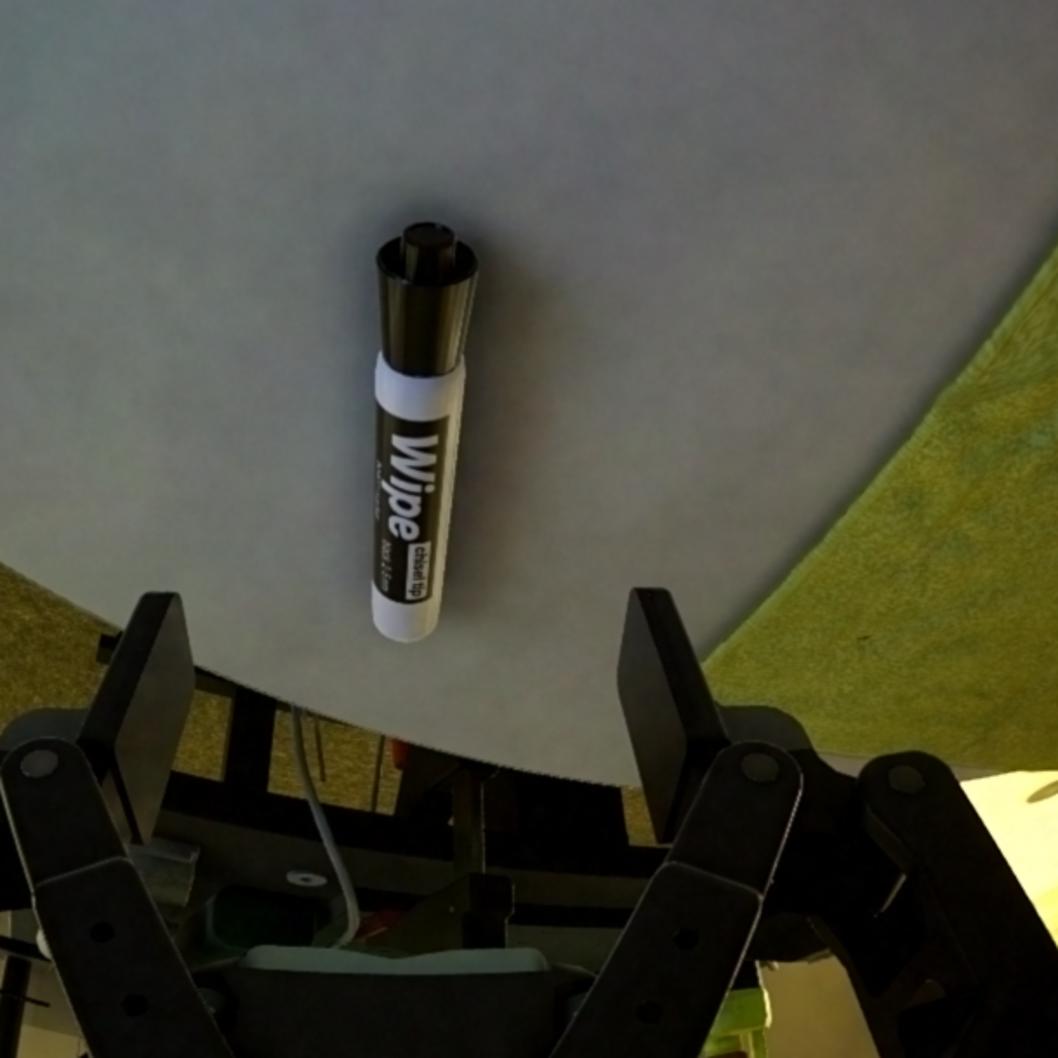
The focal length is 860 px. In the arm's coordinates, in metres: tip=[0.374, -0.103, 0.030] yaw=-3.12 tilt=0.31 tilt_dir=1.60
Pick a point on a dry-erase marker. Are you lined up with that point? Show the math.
Dry-erase marker: at (429, 435)
Spot straight below the gripper: (406, 438)
Error right in the image ≈ 0.005 m
Error up in the image ≈ 0.001 m
Image right, in the arm's axes = (cos(yaw), sin(yaw)) = (cos(-3.12), sin(-3.12)) = (-1.000, -0.022)
Image up, in the arm's axes = (-sin(yaw), cos(yaw)) = (0.022, -1.000)
Move = error right × image right + error up × image up = 0.005 × (-1.000, -0.022) + 0.001 × (0.022, -1.000) = (-0.005, -0.001) m
Target = tip + move = (0.374, -0.103) + (-0.005, -0.001) = (0.369, -0.104) m
Length of the move = √((-0.005)² + (-0.001)²) = 0.005 m
Lined up (within 0.02 m)? 0.005 < 0.02, so yes
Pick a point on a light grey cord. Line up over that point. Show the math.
Light grey cord: at (320, 824)
Spot straight below the gripper: (406, 438)
Error right in the image ≈ -0.039 m
Error up in the image ≈ -0.220 m
Image right, in the arm's axes = (cos(yaw), sin(yaw)) = (cos(-3.12), sin(-3.12)) = (-1.000, -0.022)
Image up, in the arm's axes = (-sin(yaw), cos(yaw)) = (0.022, -1.000)
Move = error right × image right + error up × image up = -0.039 × (-1.000, -0.022) + (-0.220) × (0.022, -1.000) = (0.034, 0.221) m
Target = tip + move = (0.374, -0.103) + (0.034, 0.221) = (0.408, 0.118) m
Length of the move = √(0.034² + 0.221²) = 0.224 m
Already lined up (within 0.02 m)? 0.224 ≥ 0.02, so no
